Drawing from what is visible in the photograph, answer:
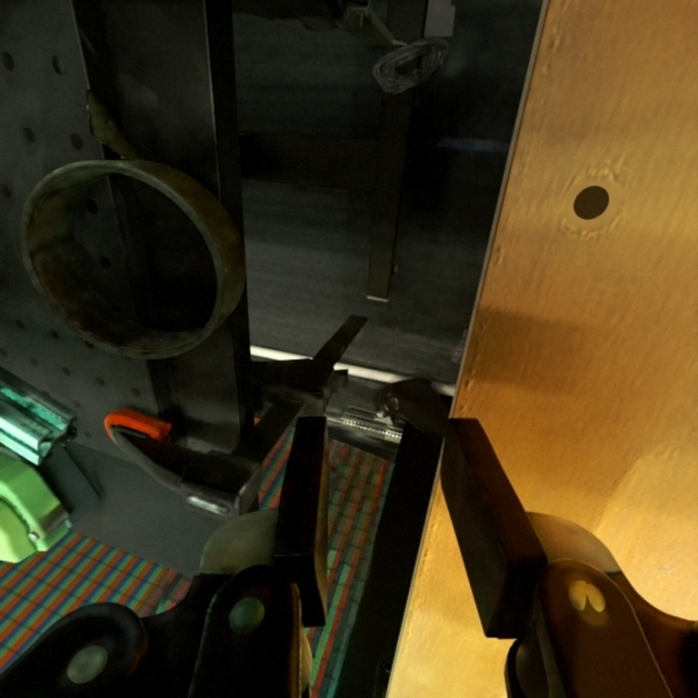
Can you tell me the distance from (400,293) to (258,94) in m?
0.60

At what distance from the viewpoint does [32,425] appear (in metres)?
0.23

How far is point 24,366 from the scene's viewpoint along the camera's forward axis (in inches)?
9.52

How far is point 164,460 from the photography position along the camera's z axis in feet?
0.65

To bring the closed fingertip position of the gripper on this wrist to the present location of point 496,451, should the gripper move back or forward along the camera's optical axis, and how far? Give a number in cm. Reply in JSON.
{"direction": "forward", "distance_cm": 6.3}

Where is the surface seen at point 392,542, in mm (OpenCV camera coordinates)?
(94, 419, 830)

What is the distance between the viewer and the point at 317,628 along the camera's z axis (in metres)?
0.73

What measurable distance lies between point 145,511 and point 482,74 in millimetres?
946

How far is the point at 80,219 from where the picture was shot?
0.572ft

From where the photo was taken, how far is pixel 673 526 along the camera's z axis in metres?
0.15

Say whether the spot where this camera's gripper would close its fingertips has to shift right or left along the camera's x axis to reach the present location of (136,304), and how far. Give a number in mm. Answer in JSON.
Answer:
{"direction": "left", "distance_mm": 114}

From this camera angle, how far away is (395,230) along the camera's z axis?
894 millimetres

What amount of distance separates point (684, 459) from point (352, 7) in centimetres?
23.8

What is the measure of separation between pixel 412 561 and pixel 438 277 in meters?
0.67

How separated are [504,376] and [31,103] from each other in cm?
21.7

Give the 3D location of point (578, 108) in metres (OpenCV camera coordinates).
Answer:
(0.061, -0.064, 0.102)

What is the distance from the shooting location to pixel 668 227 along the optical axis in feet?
0.35

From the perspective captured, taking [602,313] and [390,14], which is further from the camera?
[390,14]

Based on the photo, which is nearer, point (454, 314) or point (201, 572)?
point (201, 572)

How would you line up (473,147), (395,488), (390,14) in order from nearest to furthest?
(390,14), (473,147), (395,488)

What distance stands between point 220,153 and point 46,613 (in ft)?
3.21

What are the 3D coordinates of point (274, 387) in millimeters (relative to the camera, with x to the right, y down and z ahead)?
(-51, 26, 262)

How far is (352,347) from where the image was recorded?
117.7cm

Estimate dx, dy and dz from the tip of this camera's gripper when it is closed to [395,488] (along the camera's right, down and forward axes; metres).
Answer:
(0.110, 0.333, 0.881)

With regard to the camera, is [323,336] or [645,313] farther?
[323,336]

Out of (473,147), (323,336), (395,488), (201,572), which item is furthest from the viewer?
(323,336)

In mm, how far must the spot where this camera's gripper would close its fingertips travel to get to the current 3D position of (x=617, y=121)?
104
